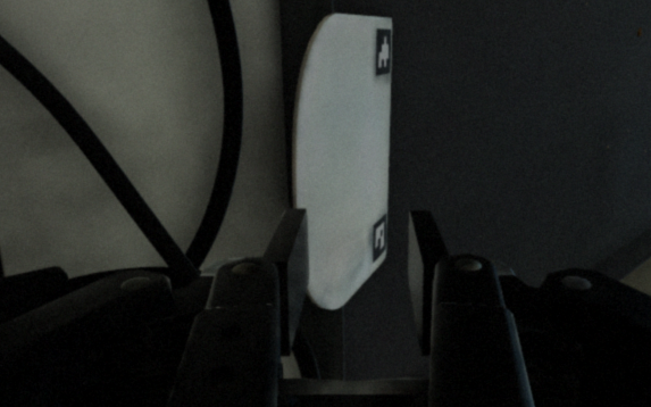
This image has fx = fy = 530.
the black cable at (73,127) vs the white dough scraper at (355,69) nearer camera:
black cable
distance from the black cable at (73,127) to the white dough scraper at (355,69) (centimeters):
10.4
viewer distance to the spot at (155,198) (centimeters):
19.3
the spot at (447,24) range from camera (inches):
10.4
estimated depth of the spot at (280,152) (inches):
8.7
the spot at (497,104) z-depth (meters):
0.308
